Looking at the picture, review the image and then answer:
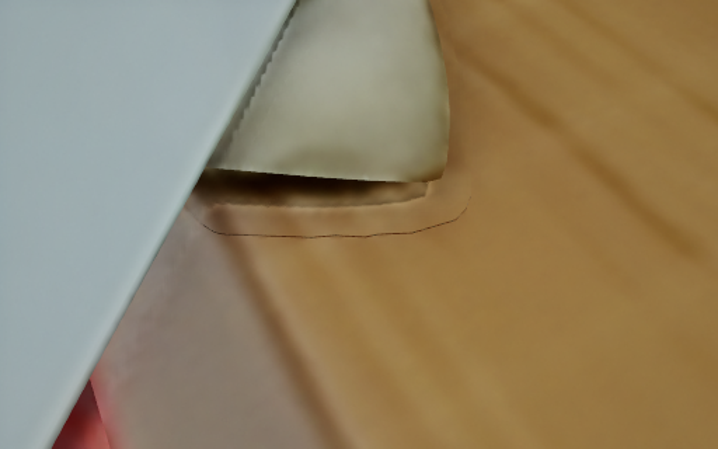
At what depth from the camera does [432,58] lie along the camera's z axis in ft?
0.60

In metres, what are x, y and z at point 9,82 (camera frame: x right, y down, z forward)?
(-0.045, -0.018, 0.077)

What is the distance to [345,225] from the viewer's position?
176 mm

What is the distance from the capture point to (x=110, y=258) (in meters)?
0.10

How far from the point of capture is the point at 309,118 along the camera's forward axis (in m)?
0.16

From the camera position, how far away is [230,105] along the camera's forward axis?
134 millimetres

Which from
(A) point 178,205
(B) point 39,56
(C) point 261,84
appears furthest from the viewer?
(C) point 261,84

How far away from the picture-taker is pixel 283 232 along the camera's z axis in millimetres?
177

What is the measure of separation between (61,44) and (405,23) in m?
0.12

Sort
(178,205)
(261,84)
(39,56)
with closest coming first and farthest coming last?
(39,56) < (178,205) < (261,84)

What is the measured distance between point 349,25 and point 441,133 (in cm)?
4.0

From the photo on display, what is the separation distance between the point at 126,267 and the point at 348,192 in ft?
0.28

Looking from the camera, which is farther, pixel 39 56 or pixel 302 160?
pixel 302 160

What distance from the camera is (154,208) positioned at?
113 millimetres

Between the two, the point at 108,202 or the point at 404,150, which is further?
the point at 404,150

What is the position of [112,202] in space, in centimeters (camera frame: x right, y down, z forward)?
(-4.2, -0.4, 10.1)

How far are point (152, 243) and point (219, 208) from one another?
0.231 feet

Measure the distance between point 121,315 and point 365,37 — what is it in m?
0.10

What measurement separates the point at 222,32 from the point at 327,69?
45 mm

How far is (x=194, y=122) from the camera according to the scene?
12.1 centimetres

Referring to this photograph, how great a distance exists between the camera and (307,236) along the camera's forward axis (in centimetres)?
17.5

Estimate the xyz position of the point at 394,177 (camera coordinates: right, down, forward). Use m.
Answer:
(0.010, -0.013, 0.164)
